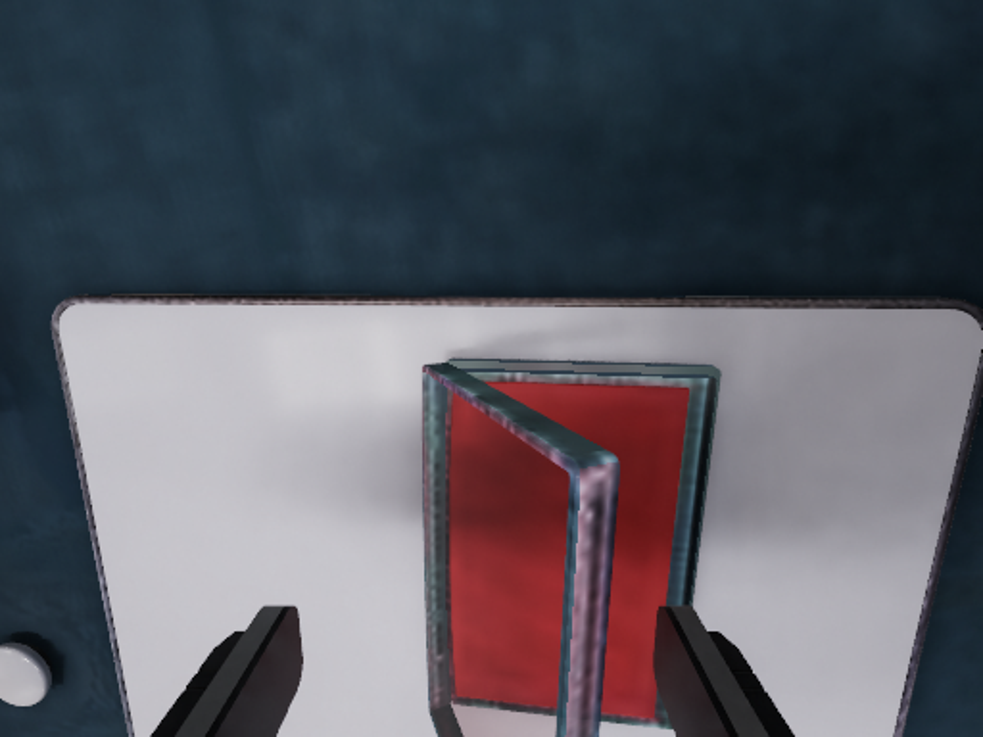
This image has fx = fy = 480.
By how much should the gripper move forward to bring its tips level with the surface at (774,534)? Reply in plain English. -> Still 32mm.
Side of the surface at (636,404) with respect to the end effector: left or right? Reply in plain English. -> From what I can see, right.
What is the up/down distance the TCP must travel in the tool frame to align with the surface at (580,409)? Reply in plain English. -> Moving 46mm up aligns it.
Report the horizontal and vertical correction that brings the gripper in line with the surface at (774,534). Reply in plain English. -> 93mm right and 4mm up.
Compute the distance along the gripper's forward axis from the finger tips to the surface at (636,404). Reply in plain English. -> Something like 28mm.
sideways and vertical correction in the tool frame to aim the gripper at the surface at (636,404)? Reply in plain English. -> You'd move 45mm right and 48mm up.
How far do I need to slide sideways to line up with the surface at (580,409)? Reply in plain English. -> Something like 29mm right.
